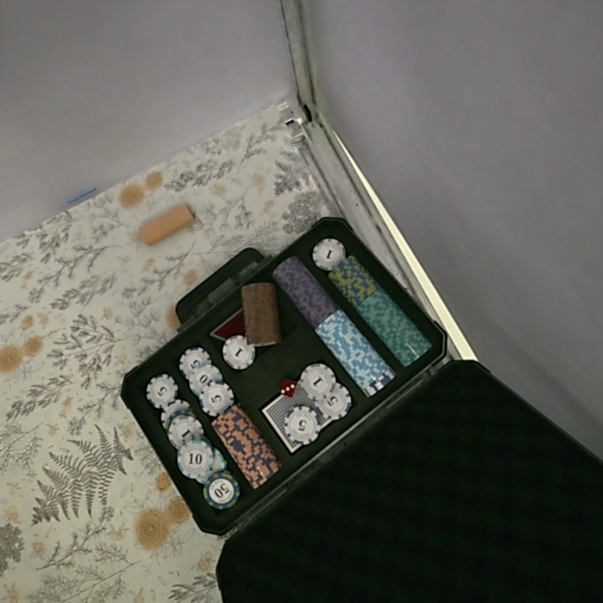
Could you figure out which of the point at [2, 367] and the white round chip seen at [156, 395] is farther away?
the point at [2, 367]
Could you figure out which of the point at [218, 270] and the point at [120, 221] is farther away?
the point at [120, 221]
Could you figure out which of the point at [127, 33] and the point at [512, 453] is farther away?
the point at [127, 33]
